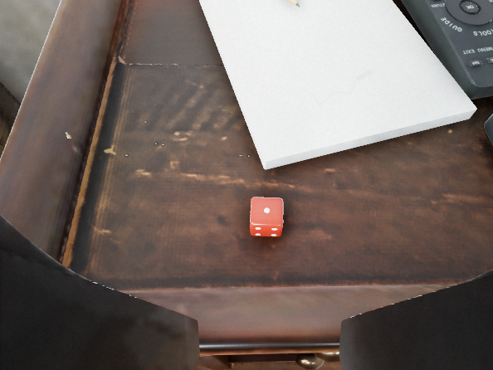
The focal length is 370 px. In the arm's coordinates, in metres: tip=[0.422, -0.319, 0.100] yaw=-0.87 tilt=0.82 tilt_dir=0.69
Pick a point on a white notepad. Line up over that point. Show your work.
White notepad: pixel (363, 51)
Where the gripper would land: (266, 348)
Gap right in the image ≈ 0.061 m
Gap up in the image ≈ 0.167 m
Image right, in the arm's axes = (cos(yaw), sin(yaw)) = (cos(-0.87), sin(-0.87)) = (0.645, -0.764)
Image up, in the arm's axes = (-sin(yaw), cos(yaw)) = (0.764, 0.645)
Move = gap right × image right + gap up × image up = 0.061 × (0.645, -0.764) + 0.167 × (0.764, 0.645) = (0.167, 0.061) m
Target = tip + move = (0.422, -0.319) + (0.167, 0.061) = (0.589, -0.258) m
Distance to move = √(0.167² + 0.061²) = 0.178 m
Lined up before the move (within 0.02 m)? 0.178 ≥ 0.02, so no
